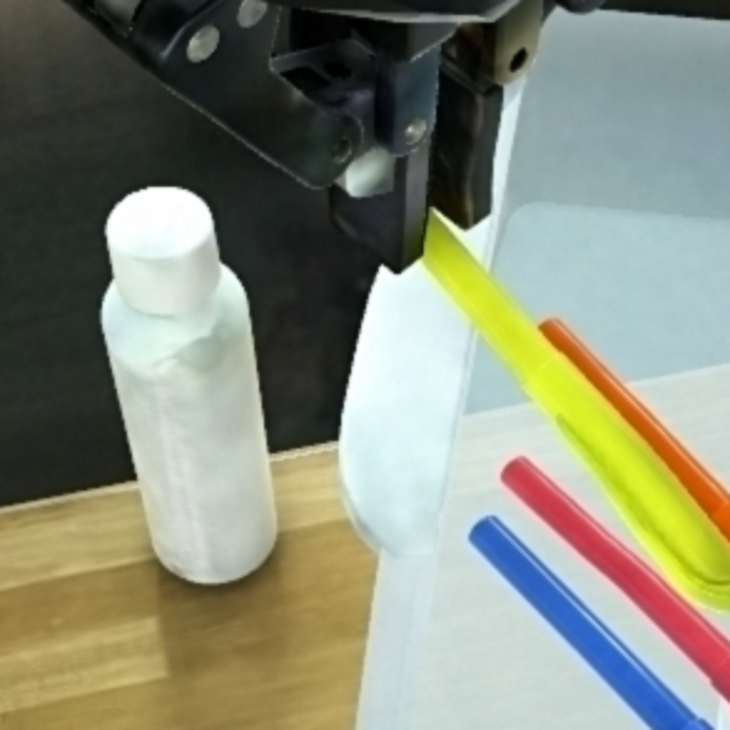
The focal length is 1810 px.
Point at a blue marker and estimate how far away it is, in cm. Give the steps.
Position in the image: (492, 531)
Edges: (475, 525), (679, 729)
Apparent size = √((679 - 475)² + (729 - 525)²) = 288 px
Real size ≈ 7.2 cm
Distance from the camera = focal length · real size / apparent size = 1810 · 7.2 / 288 = 45.2 cm
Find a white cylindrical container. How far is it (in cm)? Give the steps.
Position in the image: (215, 399)
Edges: (127, 437), (261, 416)
Apparent size = √((261 - 127)² + (437 - 416)²) = 136 px
Real size ≈ 4.8 cm
Distance from the camera = focal length · real size / apparent size = 1810 · 4.8 / 136 = 63.9 cm
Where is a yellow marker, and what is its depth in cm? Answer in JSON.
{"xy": [449, 265], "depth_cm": 35.9}
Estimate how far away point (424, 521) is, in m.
0.370
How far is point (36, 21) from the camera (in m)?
2.052
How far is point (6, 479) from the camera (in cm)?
167.0
